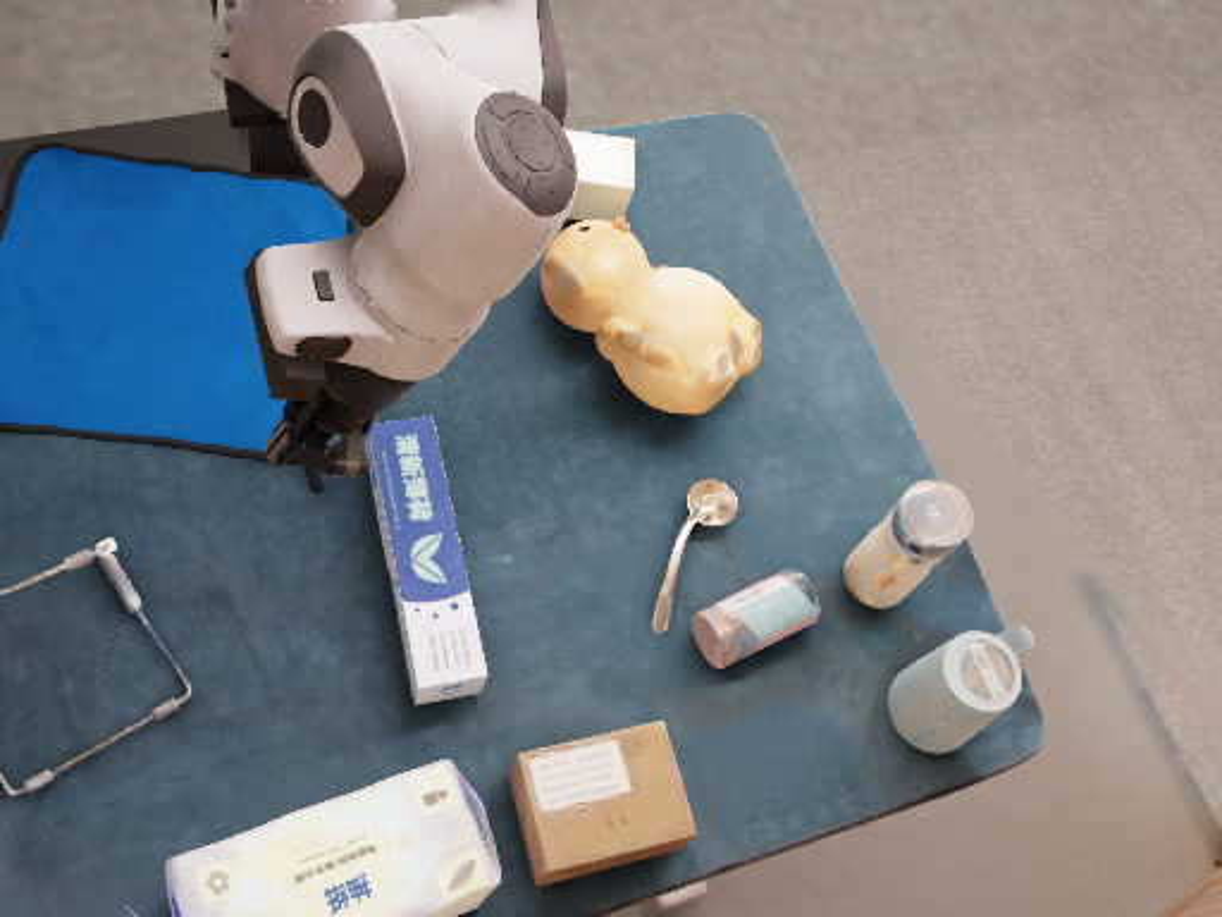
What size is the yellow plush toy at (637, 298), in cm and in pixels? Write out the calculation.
True size ≈ 19.9 cm
Opposite edges: (568, 229), (727, 388)
Size in pixels = √((727 − 568)² + (388 − 229)²) = 225 px
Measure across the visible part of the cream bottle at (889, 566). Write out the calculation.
True size ≈ 5.8 cm
Opposite edges: (862, 539), (912, 589)
Size in pixels = √((912 − 862)² + (589 − 539)²) = 71 px
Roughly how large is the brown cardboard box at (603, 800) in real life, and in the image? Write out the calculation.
True size ≈ 12.5 cm
Opposite edges: (520, 821), (682, 781)
Size in pixels = √((682 − 520)² + (821 − 781)²) = 167 px
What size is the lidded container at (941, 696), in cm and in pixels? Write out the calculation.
True size ≈ 13.3 cm
Opposite edges: (897, 730), (1033, 640)
Size in pixels = √((1033 − 897)² + (730 − 640)²) = 163 px
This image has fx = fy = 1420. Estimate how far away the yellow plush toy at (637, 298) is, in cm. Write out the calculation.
Distance = focal length × true size ÷ size in pixels = 1420 × 19.9 ÷ 225 = 125.6 cm
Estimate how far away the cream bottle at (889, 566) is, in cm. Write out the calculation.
Distance = focal length × true size ÷ size in pixels = 1420 × 5.8 ÷ 71 = 116.0 cm
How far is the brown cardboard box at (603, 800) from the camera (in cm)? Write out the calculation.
Distance = focal length × true size ÷ size in pixels = 1420 × 12.5 ÷ 167 = 106.3 cm
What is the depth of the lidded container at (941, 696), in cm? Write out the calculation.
Distance = focal length × true size ÷ size in pixels = 1420 × 13.3 ÷ 163 = 115.9 cm
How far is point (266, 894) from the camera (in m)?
0.938
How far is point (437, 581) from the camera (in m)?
1.114
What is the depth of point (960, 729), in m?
1.127
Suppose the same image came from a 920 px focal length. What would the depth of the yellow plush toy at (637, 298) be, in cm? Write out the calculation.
Distance = focal length × true size ÷ size in pixels = 920 × 19.9 ÷ 225 = 81.4 cm
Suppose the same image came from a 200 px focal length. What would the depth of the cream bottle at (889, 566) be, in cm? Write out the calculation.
Distance = focal length × true size ÷ size in pixels = 200 × 5.8 ÷ 71 = 16.3 cm
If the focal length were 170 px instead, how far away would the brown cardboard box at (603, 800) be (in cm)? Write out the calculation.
Distance = focal length × true size ÷ size in pixels = 170 × 12.5 ÷ 167 = 12.7 cm
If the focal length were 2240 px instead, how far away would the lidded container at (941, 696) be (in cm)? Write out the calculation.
Distance = focal length × true size ÷ size in pixels = 2240 × 13.3 ÷ 163 = 182.8 cm
